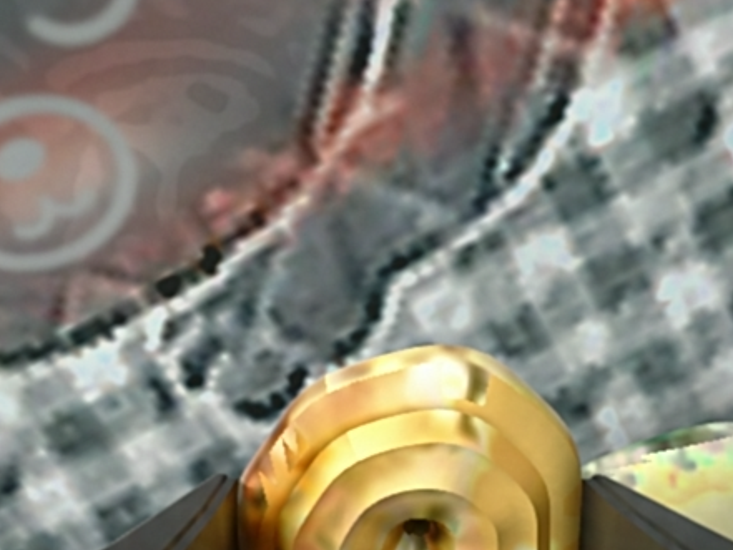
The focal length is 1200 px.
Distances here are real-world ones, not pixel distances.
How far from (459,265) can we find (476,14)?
0.146 ft

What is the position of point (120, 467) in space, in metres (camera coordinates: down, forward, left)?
(0.036, 0.225, 0.046)

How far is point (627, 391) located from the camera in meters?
0.224

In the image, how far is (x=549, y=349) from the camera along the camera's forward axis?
0.219m

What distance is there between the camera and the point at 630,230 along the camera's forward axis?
210 millimetres

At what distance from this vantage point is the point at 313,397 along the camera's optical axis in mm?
126

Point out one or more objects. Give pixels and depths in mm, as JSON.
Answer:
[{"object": "golden brown round pastry", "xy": [413, 444], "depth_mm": 122}]

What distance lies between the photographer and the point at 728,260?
0.214m

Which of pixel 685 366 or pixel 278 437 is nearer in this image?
pixel 278 437

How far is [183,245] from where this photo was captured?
8.17 inches

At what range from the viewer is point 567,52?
19.7 centimetres

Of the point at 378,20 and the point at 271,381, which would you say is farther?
the point at 271,381

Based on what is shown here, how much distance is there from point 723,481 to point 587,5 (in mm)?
88

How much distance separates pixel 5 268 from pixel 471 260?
0.081 m

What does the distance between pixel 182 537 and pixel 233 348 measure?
4.57 inches

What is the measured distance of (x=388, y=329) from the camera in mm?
216

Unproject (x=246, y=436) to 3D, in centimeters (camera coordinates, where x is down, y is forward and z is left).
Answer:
(3.0, 22.4, 2.2)

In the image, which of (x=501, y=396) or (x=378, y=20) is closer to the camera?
(x=501, y=396)
